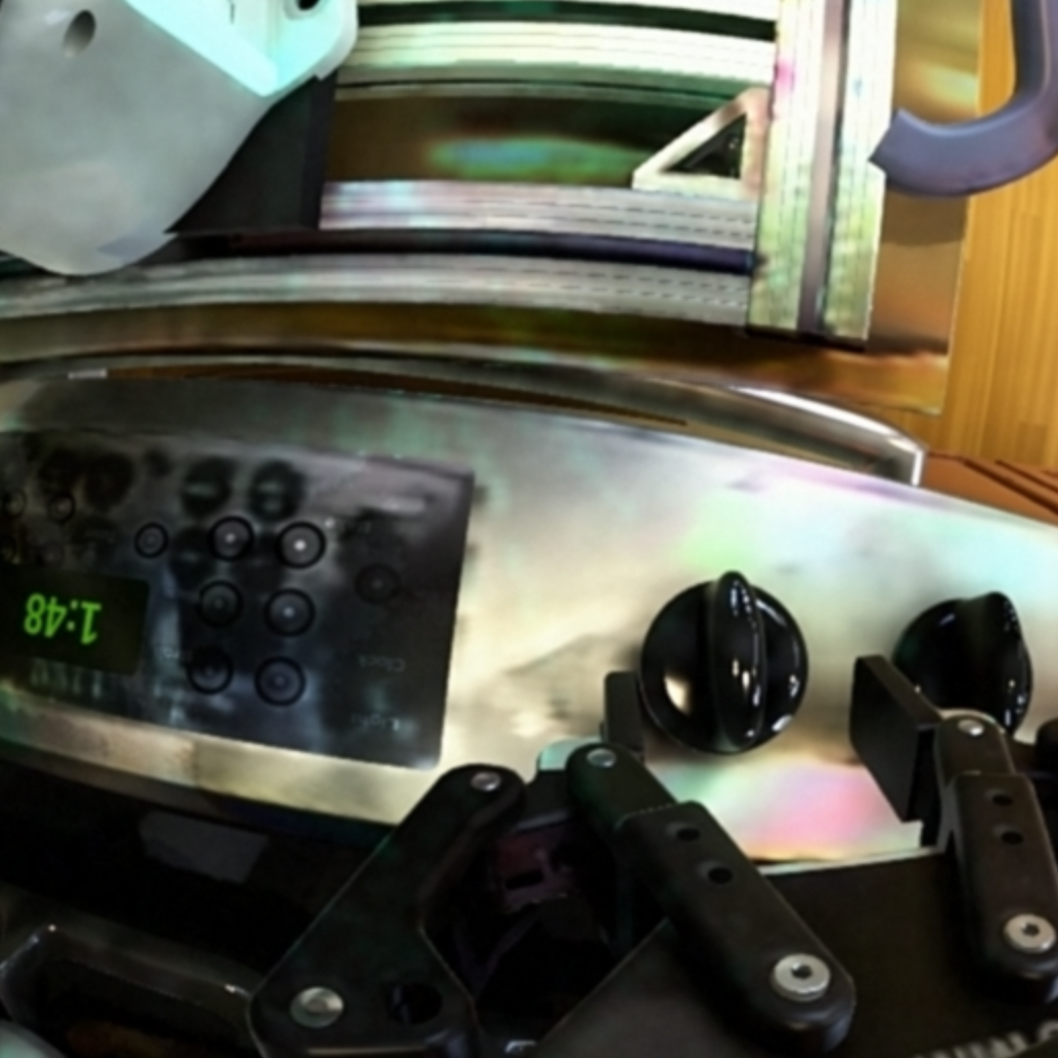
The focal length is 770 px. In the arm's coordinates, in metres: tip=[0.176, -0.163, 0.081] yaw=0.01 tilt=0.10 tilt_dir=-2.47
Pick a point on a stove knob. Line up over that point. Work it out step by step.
Stove knob: at (741, 657)
Where the gripper would land: (733, 684)
Offset right in the image ~ 0.002 m
Offset up in the image ~ 0.006 m
Image right, in the arm's axes = (cos(yaw), sin(yaw)) = (cos(0.01), sin(0.01)) = (1.000, 0.010)
Image up, in the arm's axes = (-sin(yaw), cos(yaw)) = (-0.010, 1.000)
Move = offset right * image right + offset up * image up = 0.002 * (1.000, 0.010) + 0.006 * (-0.010, 1.000) = (0.002, 0.006) m
Goal = tip + move = (0.176, -0.163) + (0.002, 0.006) = (0.178, -0.157) m
Distance to move = sqrt(0.002**2 + 0.006**2) = 0.006 m
Already lined up (within 0.02 m)? 0.006 < 0.02, so yes
